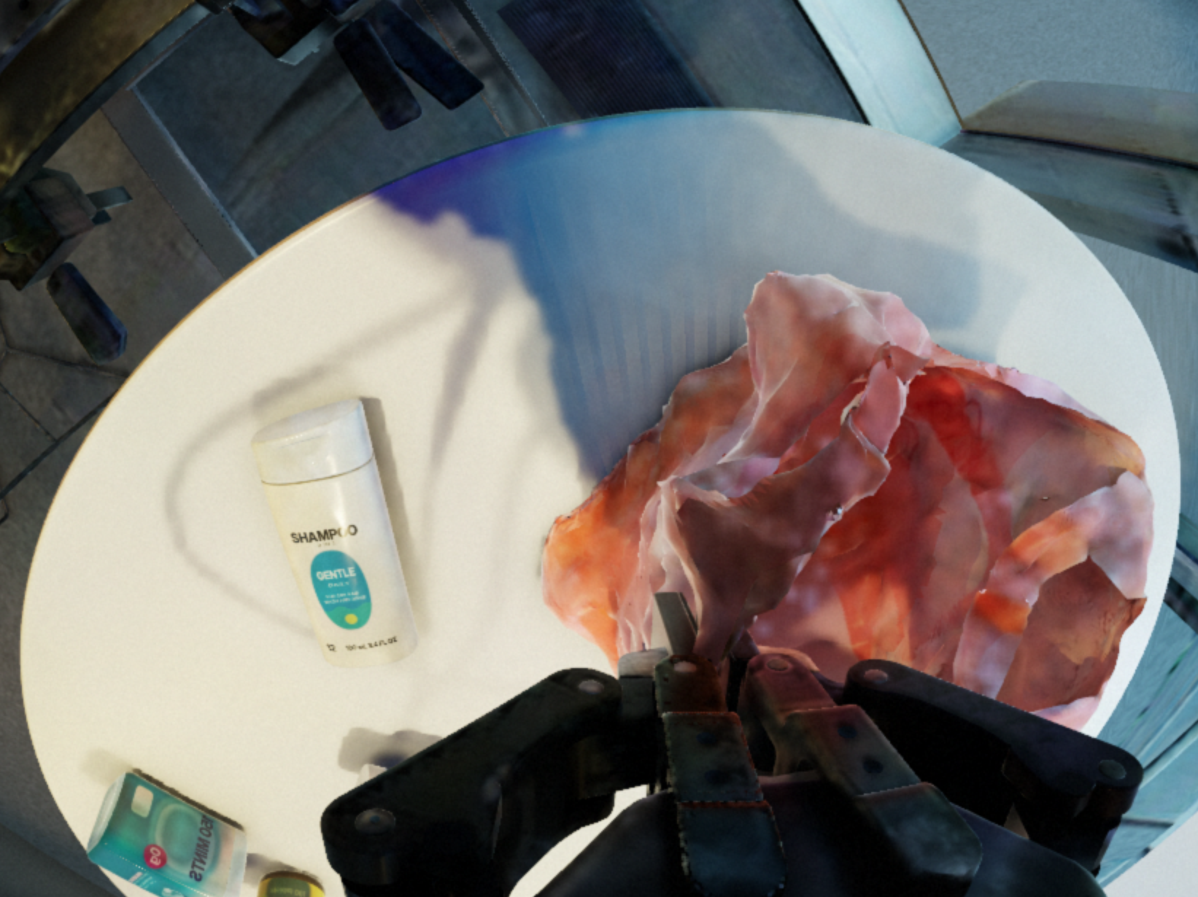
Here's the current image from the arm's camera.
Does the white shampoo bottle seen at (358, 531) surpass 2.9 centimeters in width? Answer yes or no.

Yes.

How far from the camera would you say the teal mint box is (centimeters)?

About 32 centimeters.

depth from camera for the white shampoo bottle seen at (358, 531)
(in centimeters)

About 26 centimeters.

